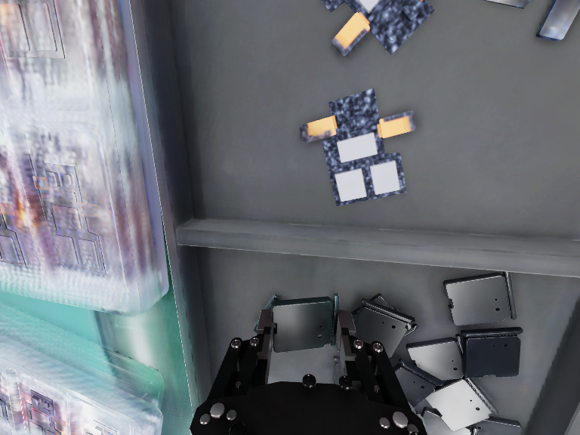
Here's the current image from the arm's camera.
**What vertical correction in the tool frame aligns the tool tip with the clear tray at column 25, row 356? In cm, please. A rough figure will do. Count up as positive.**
-13

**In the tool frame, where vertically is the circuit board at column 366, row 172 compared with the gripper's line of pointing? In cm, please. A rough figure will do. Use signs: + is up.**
9

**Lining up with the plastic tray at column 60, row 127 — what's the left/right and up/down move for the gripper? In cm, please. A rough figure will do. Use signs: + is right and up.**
(-18, 11)

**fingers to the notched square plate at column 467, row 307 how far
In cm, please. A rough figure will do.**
12

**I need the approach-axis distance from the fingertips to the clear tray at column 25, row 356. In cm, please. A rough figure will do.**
7

